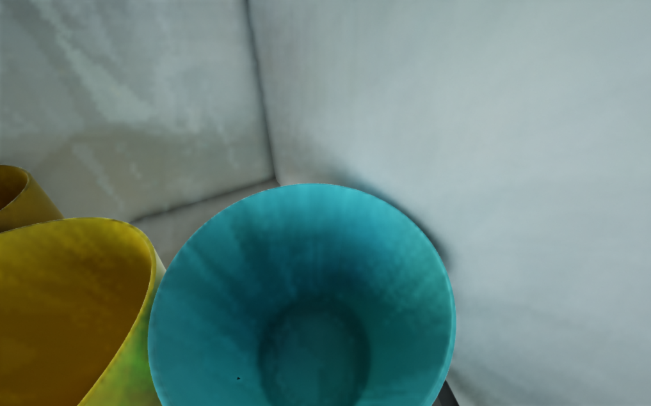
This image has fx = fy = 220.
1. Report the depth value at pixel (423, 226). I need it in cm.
7.6
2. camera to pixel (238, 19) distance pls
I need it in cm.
15.1
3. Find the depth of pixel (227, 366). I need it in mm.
75
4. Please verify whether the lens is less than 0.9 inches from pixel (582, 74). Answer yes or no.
no
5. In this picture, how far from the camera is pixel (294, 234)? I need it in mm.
103
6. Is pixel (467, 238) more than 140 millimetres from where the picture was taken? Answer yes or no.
no
